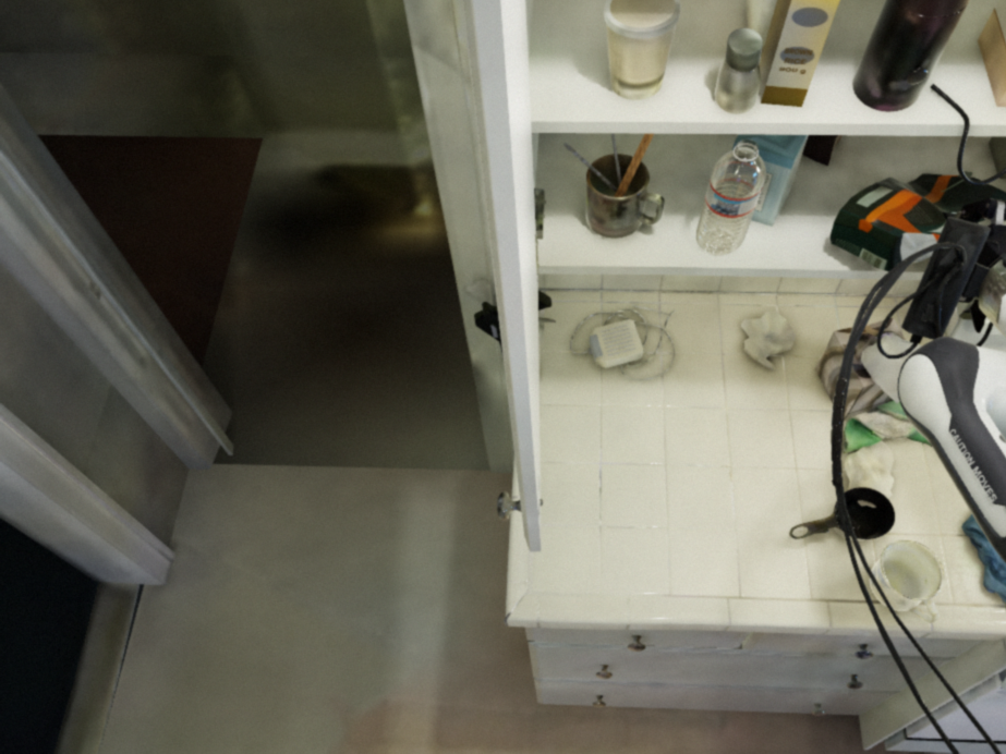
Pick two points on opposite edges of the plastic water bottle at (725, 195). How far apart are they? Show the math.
True size ~ 6.3 cm
Edge pixels: (707, 189), (756, 205)
Size in pixels = sqrt((756 - 707)**2 + (205 - 189)**2) = 52 px
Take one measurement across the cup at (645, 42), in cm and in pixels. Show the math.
True size ~ 7.1 cm
Edge pixels: (607, 32), (670, 49)
Size in pixels = sqrt((670 - 607)**2 + (49 - 32)**2) = 65 px
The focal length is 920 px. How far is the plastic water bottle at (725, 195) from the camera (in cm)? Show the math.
Distance from the camera = focal length * true size / size in pixels = 920 * 6.3 / 52 = 111.5 cm
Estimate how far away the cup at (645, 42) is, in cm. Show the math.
Distance from the camera = focal length * true size / size in pixels = 920 * 7.1 / 65 = 100.5 cm
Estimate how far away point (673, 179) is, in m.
1.272
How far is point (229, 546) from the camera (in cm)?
243.3
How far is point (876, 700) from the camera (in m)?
1.927
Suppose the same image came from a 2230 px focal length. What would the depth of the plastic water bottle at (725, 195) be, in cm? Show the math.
Distance from the camera = focal length * true size / size in pixels = 2230 * 6.3 / 52 = 270.2 cm
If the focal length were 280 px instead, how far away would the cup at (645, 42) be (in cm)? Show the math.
Distance from the camera = focal length * true size / size in pixels = 280 * 7.1 / 65 = 30.6 cm
